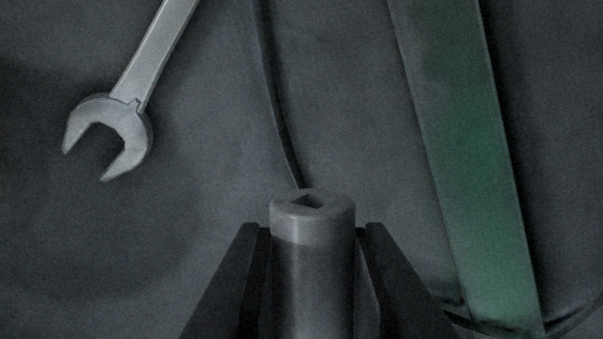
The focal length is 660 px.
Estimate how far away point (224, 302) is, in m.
0.102
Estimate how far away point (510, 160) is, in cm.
21.7
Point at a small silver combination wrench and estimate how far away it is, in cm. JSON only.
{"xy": [103, 109], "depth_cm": 21.6}
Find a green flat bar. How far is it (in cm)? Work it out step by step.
Position in the image: (451, 86)
Edges: (432, 176), (509, 156)
Apparent size = √((509 − 432)² + (176 − 156)²) = 80 px
Physical size ≈ 2.6 cm
Depth = focal length × physical size / apparent size = 660 × 2.6 / 80 = 21.4 cm
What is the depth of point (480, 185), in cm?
22.1
